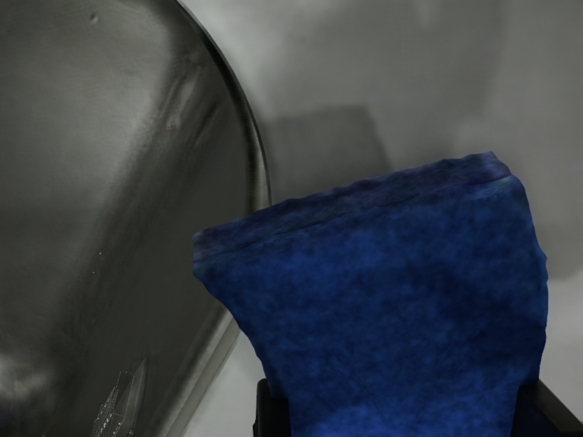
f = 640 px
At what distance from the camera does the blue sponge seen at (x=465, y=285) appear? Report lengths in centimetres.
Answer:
13.4
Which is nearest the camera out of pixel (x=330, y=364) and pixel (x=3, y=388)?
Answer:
pixel (x=330, y=364)
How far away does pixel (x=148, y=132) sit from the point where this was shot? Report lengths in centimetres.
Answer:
41.2
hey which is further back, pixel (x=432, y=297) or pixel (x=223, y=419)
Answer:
pixel (x=223, y=419)
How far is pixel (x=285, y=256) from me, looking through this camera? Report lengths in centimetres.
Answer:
12.9
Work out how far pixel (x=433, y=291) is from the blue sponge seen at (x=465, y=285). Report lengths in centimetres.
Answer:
0.7
